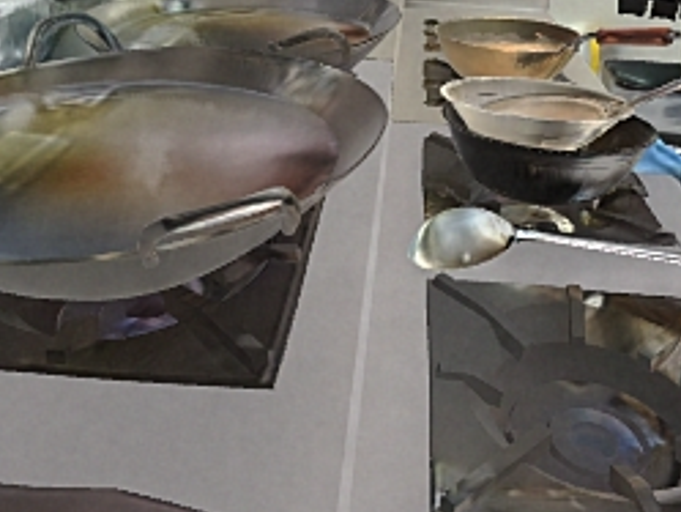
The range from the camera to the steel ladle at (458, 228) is 31 inches.
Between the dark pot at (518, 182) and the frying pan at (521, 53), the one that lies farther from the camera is the frying pan.
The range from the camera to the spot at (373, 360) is 27 inches.
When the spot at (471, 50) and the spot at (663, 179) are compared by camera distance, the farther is the spot at (471, 50).
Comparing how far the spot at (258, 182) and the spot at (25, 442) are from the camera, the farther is the spot at (258, 182).
